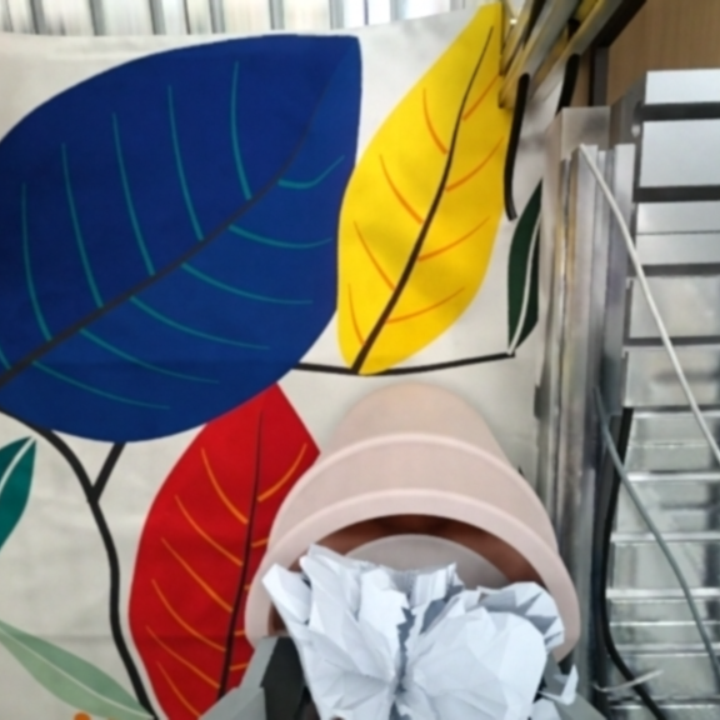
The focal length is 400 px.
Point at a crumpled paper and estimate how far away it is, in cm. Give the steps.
Position in the image: (383, 646)
Edge pixels: (288, 631), (563, 631)
Span in the image = 563 - 288 = 275 px
True span ≈ 6.9 cm
Distance = focal length * true span / span in the image = 400 * 6.9 / 275 = 10.0 cm
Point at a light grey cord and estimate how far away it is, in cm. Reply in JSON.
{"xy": [703, 423], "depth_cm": 19.9}
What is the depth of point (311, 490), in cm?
16.2
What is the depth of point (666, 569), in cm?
24.8
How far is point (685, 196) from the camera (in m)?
0.22
